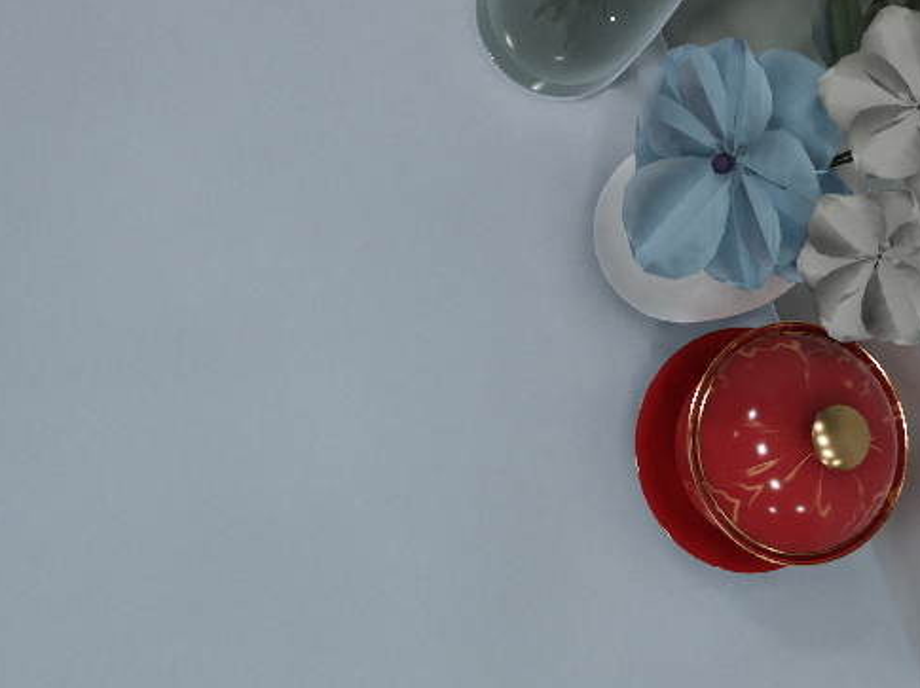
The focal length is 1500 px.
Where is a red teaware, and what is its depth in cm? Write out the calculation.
Location: (816, 436)
Edge pixels: (795, 331), (795, 554)
Span in pixels = 554 - 331 = 223 px
True span: about 9.9 cm
Distance from the camera = focal length * true span / span in pixels = 1500 * 9.9 / 223 = 66.6 cm
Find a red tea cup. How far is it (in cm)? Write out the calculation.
Location: (689, 408)
Edge pixels: (706, 369), (888, 517)
Span in pixels = sqrt((888 - 706)^2 + (517 - 369)^2) = 235 px
True span: about 10.9 cm
Distance from the camera = focal length * true span / span in pixels = 1500 * 10.9 / 235 = 69.6 cm
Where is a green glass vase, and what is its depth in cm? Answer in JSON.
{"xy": [552, 6], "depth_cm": 65.0}
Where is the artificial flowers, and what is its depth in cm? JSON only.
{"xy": [862, 258], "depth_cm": 50.8}
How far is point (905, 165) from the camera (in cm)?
47.7
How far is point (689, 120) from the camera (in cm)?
56.4
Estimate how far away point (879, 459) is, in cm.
66.7
